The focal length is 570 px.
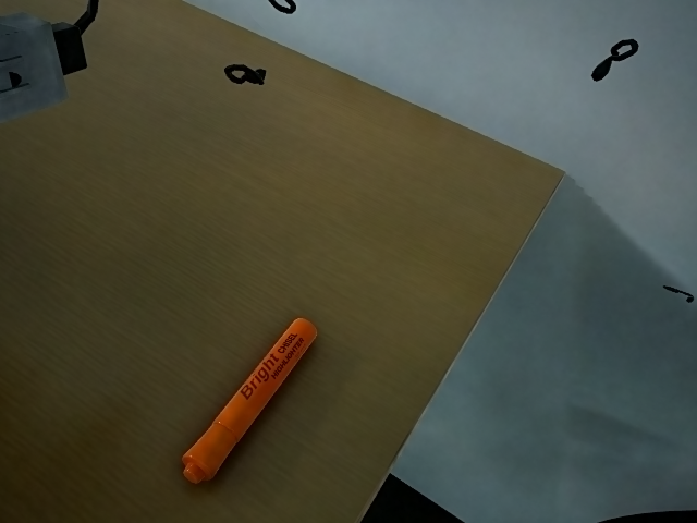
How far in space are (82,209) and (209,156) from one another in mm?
126

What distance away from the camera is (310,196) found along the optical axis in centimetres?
50.8

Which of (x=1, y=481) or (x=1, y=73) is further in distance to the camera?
(x=1, y=481)

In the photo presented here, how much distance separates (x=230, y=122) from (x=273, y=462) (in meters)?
0.361

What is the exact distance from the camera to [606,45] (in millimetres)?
539

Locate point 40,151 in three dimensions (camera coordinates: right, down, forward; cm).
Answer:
(-26.0, -9.2, 48.5)

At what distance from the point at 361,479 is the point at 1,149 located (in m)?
0.397

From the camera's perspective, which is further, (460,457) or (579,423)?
(460,457)

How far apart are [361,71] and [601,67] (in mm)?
536

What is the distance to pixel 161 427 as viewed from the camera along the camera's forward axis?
0.327 metres

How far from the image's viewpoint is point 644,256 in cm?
62.8

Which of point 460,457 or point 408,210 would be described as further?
point 460,457

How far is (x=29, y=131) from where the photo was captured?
1.649ft

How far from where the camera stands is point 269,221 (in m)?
0.473

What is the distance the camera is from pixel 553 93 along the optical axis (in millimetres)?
586

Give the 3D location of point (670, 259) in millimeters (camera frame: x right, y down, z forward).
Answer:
(344, -2, 615)

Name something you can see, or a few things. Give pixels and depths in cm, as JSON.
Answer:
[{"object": "orange highlighter", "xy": [290, 349], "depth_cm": 36.1}]

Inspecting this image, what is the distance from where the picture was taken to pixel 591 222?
25.13 inches
